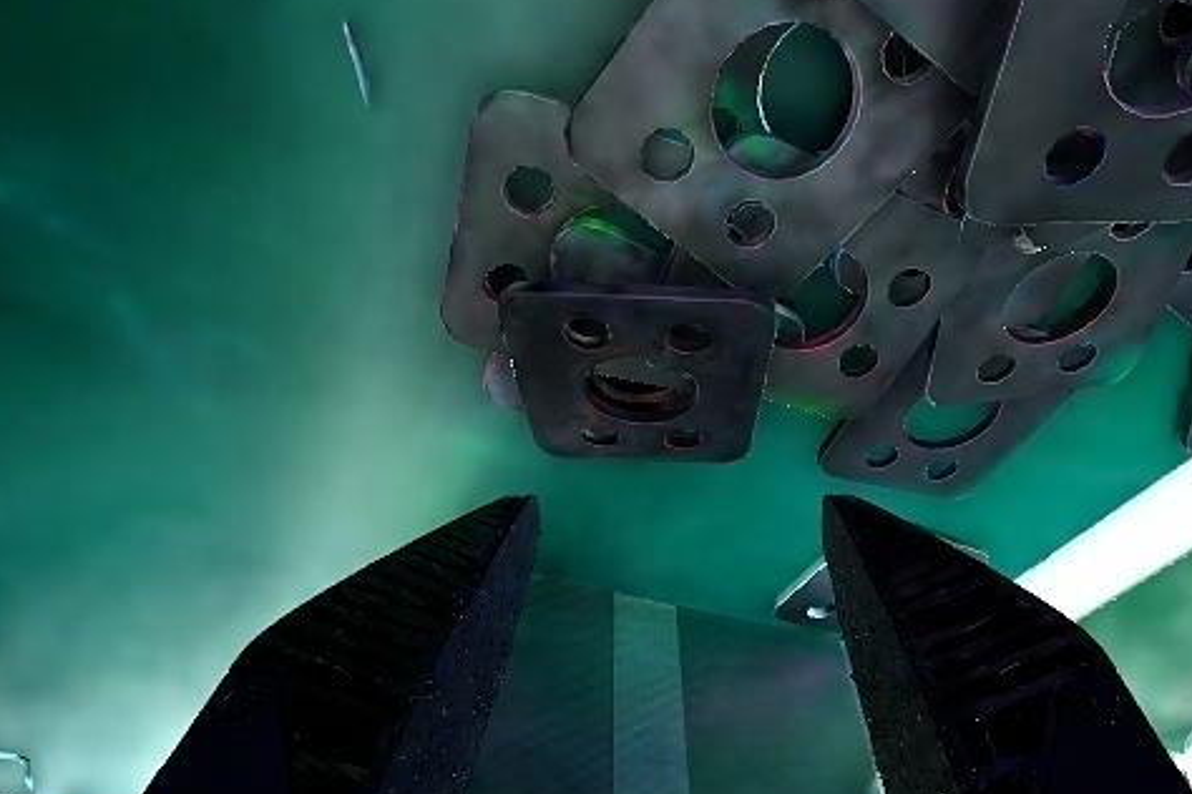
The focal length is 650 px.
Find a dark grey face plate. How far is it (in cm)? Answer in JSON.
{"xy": [883, 124], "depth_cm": 10.8}
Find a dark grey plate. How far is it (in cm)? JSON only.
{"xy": [720, 360], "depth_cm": 12.8}
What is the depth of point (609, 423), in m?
0.147
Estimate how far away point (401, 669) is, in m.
0.085
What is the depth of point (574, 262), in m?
0.127
